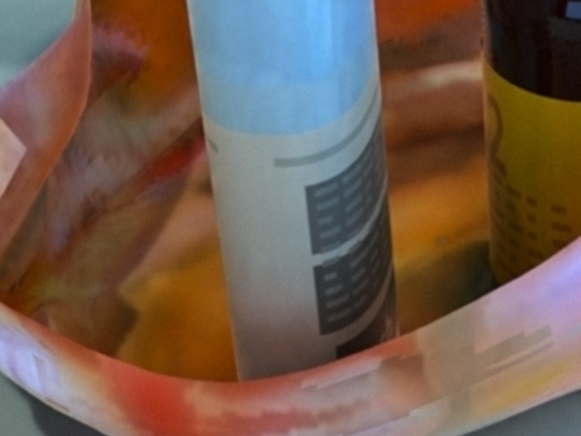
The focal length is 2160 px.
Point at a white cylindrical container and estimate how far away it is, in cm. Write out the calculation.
Location: (312, 228)
Edge pixels: (213, 204), (387, 180)
Span in pixels = √((387 − 213)² + (204 − 180)²) = 176 px
Actual span ≈ 3.6 cm
Distance from the camera = focal length × actual span / span in pixels = 2160 × 3.6 / 176 = 44.2 cm
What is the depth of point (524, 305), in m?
0.395
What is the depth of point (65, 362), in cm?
41.3
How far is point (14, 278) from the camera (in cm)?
49.1
